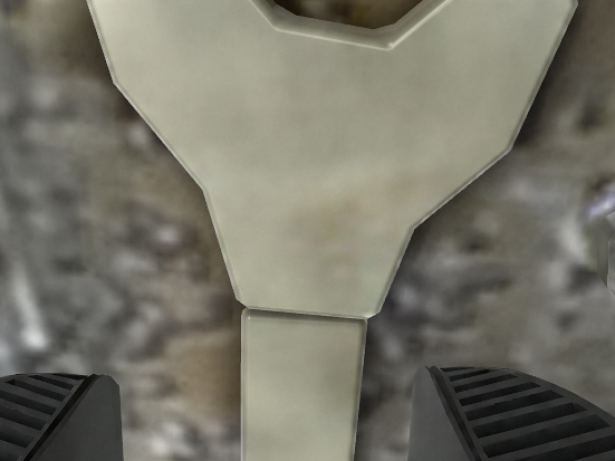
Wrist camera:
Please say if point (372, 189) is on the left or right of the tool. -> Right.
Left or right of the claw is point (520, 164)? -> Right.
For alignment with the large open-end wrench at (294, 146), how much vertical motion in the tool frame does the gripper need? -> Up: 3.5 centimetres.
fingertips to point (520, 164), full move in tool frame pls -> Right: 3.5 centimetres; up: 3.1 centimetres; forward: 2.1 centimetres.
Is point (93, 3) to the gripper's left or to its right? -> Left.
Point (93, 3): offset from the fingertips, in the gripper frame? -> Left: 2.1 centimetres; up: 5.3 centimetres; forward: 1.1 centimetres.
